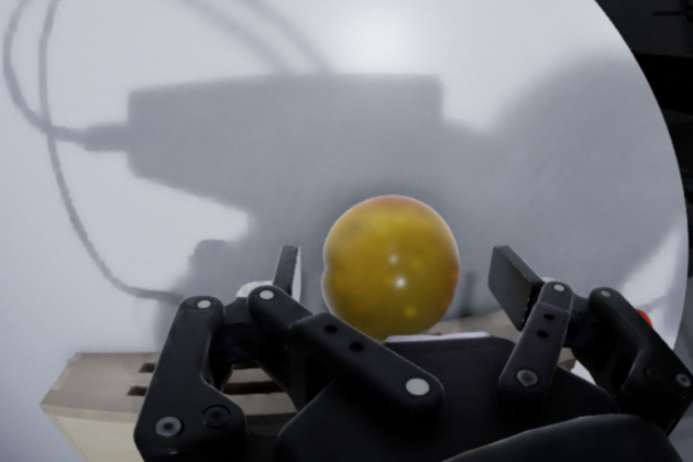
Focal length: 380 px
the depth at the point at 129,56 (millimeters)? Just the number.
Answer: 149
Report the distance the point at 339,135 lies ahead of the fingertips along the gripper's heading. (Unit: millimeters) Just the number.
Answer: 15
Looking at the gripper, is the point at 8,385 off to its left or its right?
Answer: left
How far in the gripper's pointing direction does the point at 8,385 lie beyond the fingertips (millimeters)? Just the number.
Answer: 6
Looking at the image, how far left or right of the fingertips is the point at 129,56 (millimeters)? Just the number. Count right as positive.
Answer: -123
